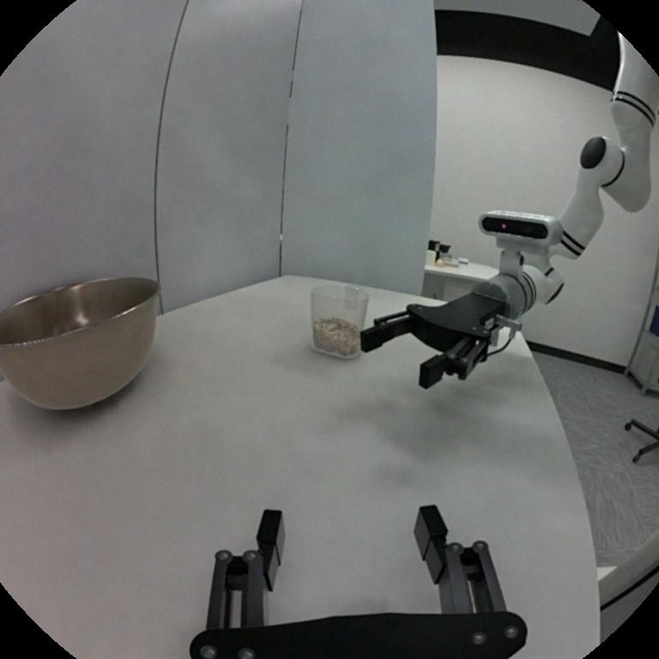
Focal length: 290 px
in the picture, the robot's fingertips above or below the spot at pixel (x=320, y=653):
above
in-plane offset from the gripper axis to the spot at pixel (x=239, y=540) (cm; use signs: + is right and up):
[-5.9, -3.7]
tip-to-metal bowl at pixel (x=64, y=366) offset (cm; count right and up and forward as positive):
[-21.1, 4.8, 5.8]
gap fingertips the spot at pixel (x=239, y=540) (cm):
7.3
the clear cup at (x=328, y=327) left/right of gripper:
left
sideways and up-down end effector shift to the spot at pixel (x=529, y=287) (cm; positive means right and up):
[22.6, 10.8]
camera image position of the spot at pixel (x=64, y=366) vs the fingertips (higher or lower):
higher
